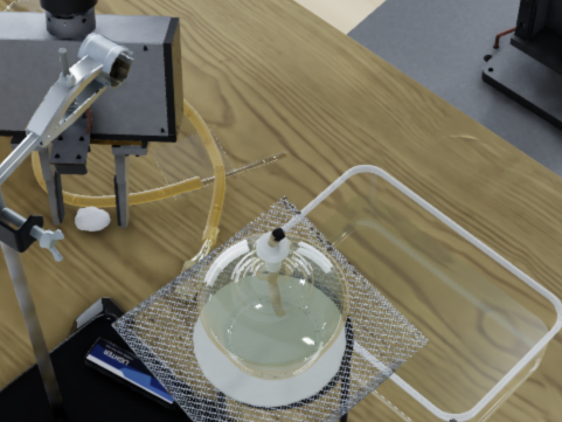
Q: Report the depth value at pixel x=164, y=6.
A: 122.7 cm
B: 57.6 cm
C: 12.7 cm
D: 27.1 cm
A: A
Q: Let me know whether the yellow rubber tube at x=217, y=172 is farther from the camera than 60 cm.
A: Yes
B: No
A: A
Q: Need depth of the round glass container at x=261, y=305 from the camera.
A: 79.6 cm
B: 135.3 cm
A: A
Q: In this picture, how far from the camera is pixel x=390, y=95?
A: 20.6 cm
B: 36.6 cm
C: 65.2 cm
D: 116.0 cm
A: D
